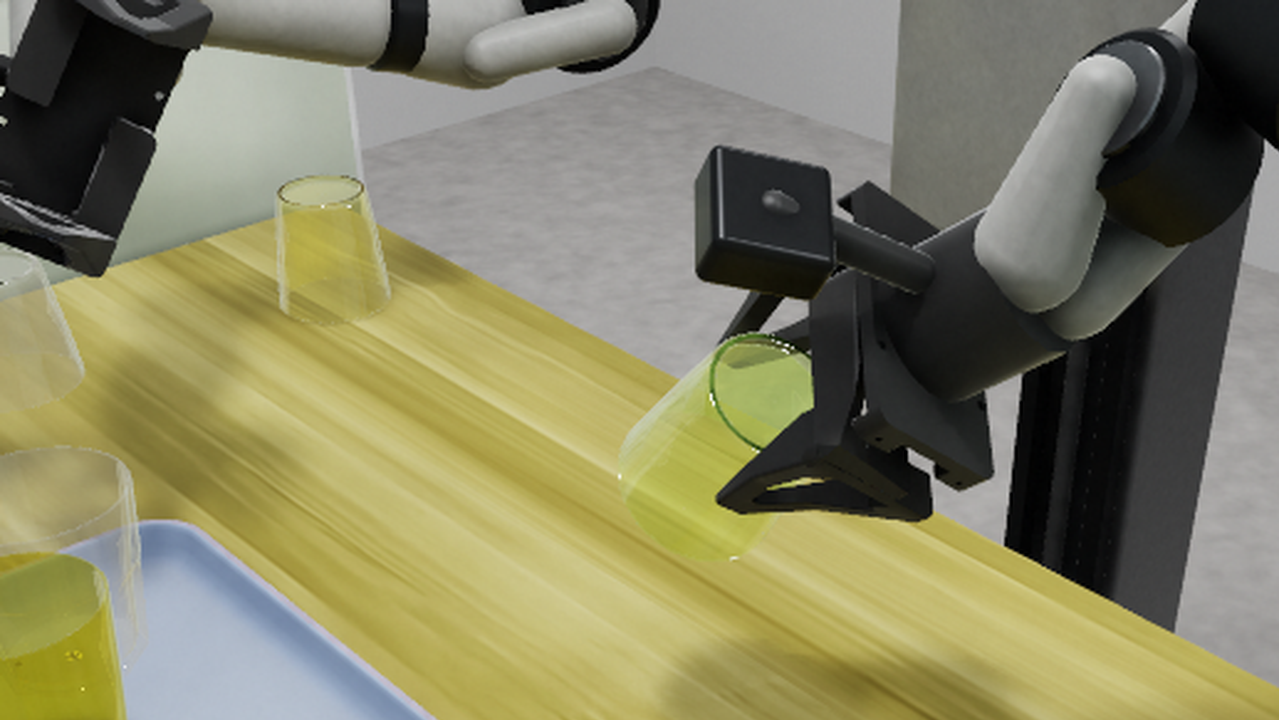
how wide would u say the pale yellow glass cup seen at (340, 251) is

approx. 6.4 centimeters

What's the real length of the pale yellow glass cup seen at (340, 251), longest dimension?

approx. 9.6 centimeters

